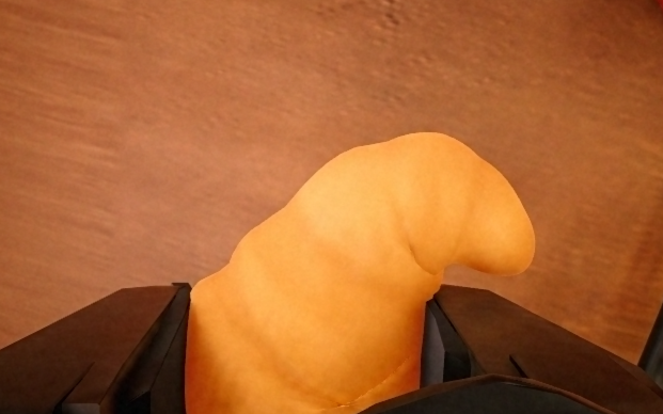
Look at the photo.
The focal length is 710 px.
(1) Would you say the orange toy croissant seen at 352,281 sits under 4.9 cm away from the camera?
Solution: No
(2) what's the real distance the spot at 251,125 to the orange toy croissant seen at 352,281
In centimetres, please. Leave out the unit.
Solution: 10.2
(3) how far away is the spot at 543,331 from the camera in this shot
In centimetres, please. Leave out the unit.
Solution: 7.9
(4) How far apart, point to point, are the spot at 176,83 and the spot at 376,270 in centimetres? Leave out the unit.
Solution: 11.0
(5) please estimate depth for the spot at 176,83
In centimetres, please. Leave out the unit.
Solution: 18.1
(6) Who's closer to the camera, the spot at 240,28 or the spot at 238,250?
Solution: spot at 238,250
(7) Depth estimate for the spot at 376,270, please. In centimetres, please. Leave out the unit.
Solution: 8.9
